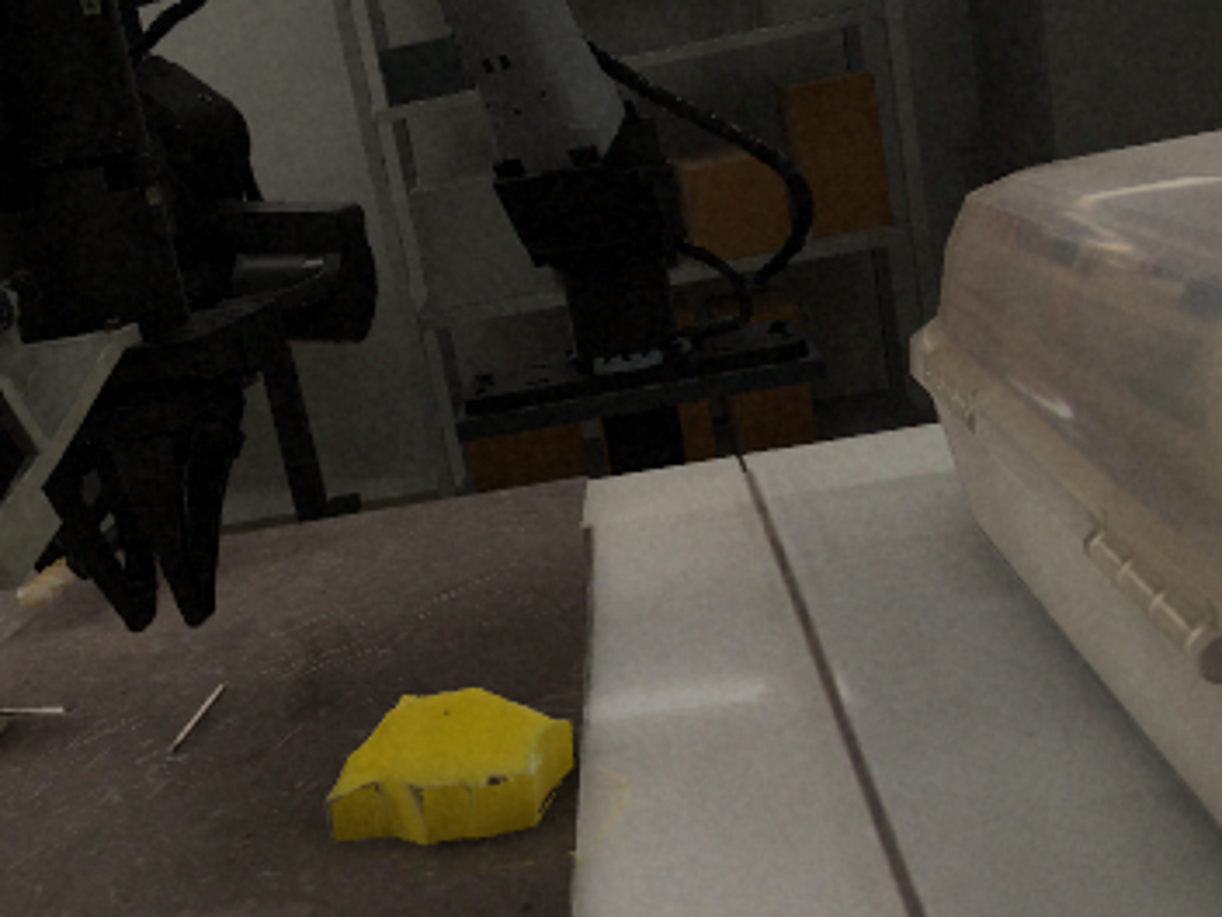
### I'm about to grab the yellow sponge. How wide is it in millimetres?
41 mm

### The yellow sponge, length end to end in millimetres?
65 mm

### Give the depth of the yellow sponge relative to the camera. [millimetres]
350 mm

